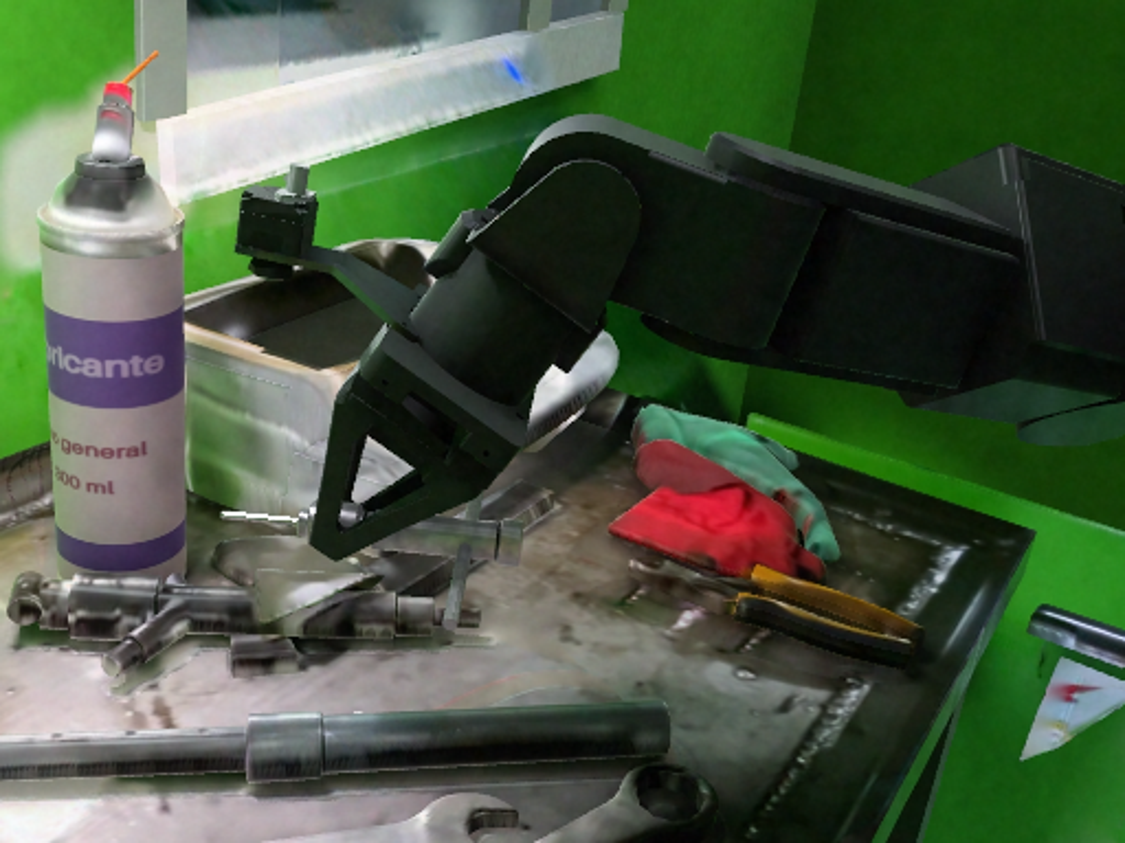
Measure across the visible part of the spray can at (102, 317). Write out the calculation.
True size: about 6.4 cm
Opposite edges: (44, 318), (184, 317)
Apparent size = sqrt((184 - 44)^2 + (318 - 317)^2) = 140 px
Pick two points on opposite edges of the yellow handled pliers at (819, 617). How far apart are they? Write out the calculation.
True size: about 16.2 cm
Opposite edges: (640, 557), (917, 650)
Apparent size = sqrt((917 - 640)^2 + (650 - 557)^2) = 292 px
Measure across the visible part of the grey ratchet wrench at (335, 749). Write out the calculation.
True size: about 2.4 cm
Opposite edges: (333, 715), (337, 772)
Apparent size = sqrt((337 - 333)^2 + (772 - 715)^2) = 57 px
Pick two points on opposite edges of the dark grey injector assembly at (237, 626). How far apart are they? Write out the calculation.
True size: about 20.1 cm
Opposite edges: (13, 621), (432, 631)
Apparent size = sqrt((432 - 13)^2 + (631 - 621)^2) = 419 px
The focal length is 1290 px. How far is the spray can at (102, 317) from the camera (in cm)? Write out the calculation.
Depth = focal length * true size / apparent size = 1290 * 6.4 / 140 = 59.0 cm
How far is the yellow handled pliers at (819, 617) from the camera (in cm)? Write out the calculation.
Depth = focal length * true size / apparent size = 1290 * 16.2 / 292 = 71.6 cm
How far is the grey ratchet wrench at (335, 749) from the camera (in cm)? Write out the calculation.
Depth = focal length * true size / apparent size = 1290 * 2.4 / 57 = 54.3 cm
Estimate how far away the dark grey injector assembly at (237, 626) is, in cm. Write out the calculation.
Depth = focal length * true size / apparent size = 1290 * 20.1 / 419 = 61.9 cm
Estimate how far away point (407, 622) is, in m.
0.65
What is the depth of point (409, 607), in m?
0.66
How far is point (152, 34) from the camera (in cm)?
84.6
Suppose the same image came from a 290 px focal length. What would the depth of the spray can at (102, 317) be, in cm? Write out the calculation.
Depth = focal length * true size / apparent size = 290 * 6.4 / 140 = 13.3 cm
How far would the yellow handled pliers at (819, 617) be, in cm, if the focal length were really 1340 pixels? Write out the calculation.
Depth = focal length * true size / apparent size = 1340 * 16.2 / 292 = 74.3 cm
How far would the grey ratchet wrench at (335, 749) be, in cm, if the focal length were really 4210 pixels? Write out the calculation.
Depth = focal length * true size / apparent size = 4210 * 2.4 / 57 = 177.3 cm
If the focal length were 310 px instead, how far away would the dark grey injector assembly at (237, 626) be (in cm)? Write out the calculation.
Depth = focal length * true size / apparent size = 310 * 20.1 / 419 = 14.9 cm
